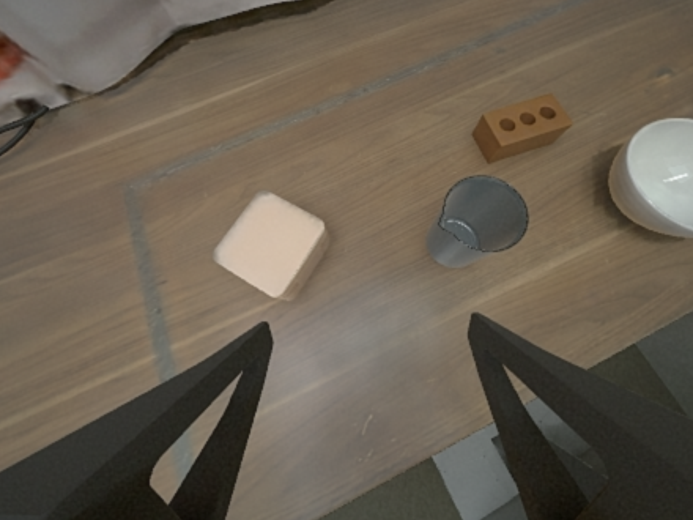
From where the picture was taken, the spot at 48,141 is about 0.40 m away.
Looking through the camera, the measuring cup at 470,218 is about 0.30 m away.
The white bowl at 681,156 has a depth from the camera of 0.28 m.
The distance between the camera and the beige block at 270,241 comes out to 0.27 m.
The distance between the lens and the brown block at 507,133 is 0.29 m.
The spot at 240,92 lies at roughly 0.39 m from the camera.
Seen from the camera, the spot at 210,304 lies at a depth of 0.32 m.
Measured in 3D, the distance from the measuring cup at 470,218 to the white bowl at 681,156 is 0.27 m.
